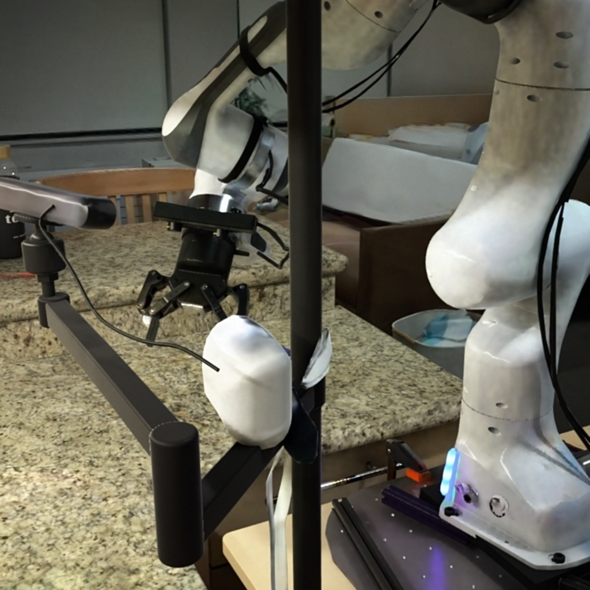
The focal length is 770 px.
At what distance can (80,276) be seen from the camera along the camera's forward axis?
149.2cm

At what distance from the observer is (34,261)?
0.704 m

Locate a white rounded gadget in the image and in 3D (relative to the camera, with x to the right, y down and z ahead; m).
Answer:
[266,394], at (-0.021, 0.073, 0.567)

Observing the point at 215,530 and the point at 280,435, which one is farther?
the point at 215,530

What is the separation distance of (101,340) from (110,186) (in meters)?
1.513

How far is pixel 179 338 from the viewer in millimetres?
1500

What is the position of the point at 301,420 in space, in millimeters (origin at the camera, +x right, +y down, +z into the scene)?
(5, 100, 615)

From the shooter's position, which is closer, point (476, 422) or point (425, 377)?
point (476, 422)

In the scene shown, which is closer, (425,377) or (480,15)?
(480,15)

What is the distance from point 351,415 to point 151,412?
2.388 ft

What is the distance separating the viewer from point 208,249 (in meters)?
1.049

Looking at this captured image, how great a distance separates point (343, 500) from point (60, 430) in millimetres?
439

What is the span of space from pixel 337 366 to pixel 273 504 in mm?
299

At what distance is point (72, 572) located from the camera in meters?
0.848

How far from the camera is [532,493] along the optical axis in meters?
0.894

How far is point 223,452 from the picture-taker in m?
1.092

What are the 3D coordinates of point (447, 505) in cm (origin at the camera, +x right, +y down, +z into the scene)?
(19.4, 26.7, 98.4)

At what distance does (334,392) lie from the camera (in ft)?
4.187
